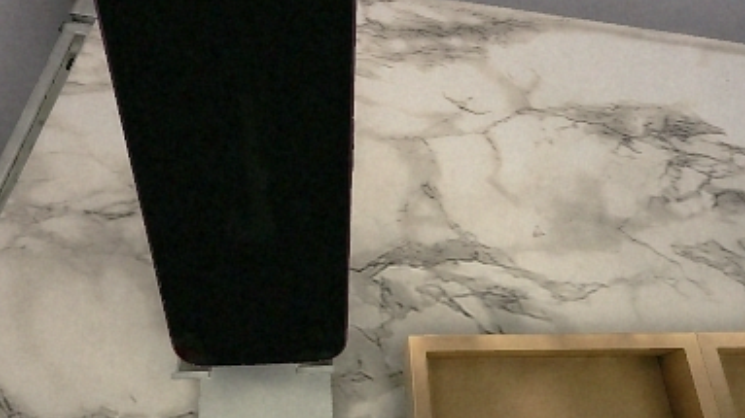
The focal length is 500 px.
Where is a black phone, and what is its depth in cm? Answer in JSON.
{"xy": [191, 35], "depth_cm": 13.8}
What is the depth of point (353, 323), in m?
0.277
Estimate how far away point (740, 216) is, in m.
0.306
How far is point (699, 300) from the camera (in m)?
0.285
